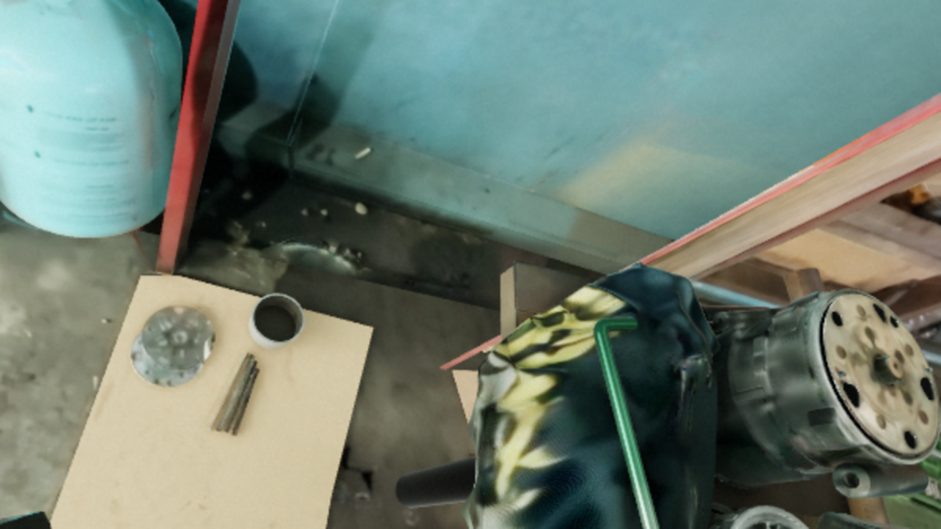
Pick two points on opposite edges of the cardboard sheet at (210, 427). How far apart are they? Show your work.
True span ~ 34.2 cm
Edges: (94, 401), (341, 457)
Span in pixels = sqrt((341 - 94)**2 + (457 - 401)**2) = 253 px
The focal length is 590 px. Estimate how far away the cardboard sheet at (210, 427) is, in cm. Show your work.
Distance from the camera = focal length * true span / span in pixels = 590 * 34.2 / 253 = 79.8 cm
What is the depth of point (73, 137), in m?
0.656
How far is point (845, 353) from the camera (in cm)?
34.7
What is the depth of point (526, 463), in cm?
34.9
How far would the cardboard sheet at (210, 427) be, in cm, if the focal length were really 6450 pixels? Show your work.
Distance from the camera = focal length * true span / span in pixels = 6450 * 34.2 / 253 = 871.9 cm
